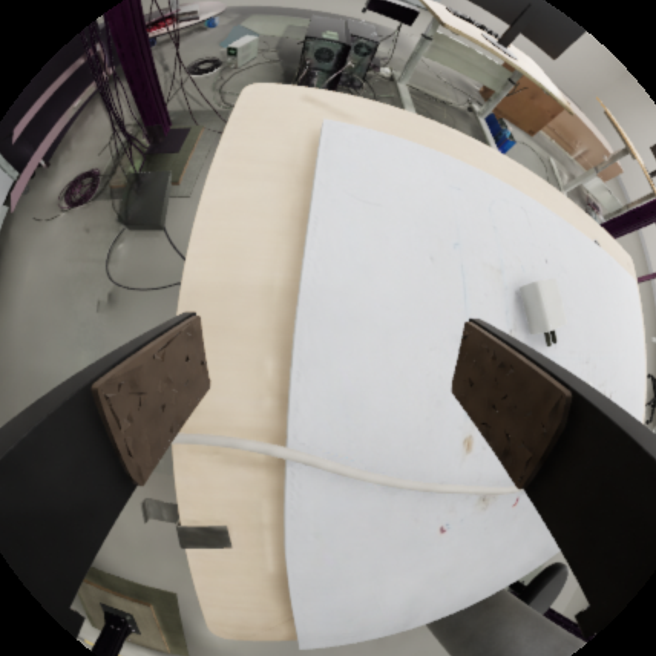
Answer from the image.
(1) Range to the surface at 62,334 in millimetres?
Solution: 649 mm
(2) Where along the depth axis is the white cord located at 206,440, counting from the camera in millimetres?
Solution: 152 mm
(3) How far does the camera sit from the surface at 491,465 in millimetres?
Solution: 190 mm
(4) Give the 3D distance separating the white cord located at 206,440 and the surface at 367,515. [millimetres]
Solution: 124 mm
(5) Camera distance of the surface at 48,232 in millimetres?
Solution: 665 mm
(6) How much is the distance from the surface at 48,232 to the surface at 491,465 in millimetres?
Solution: 1498 mm
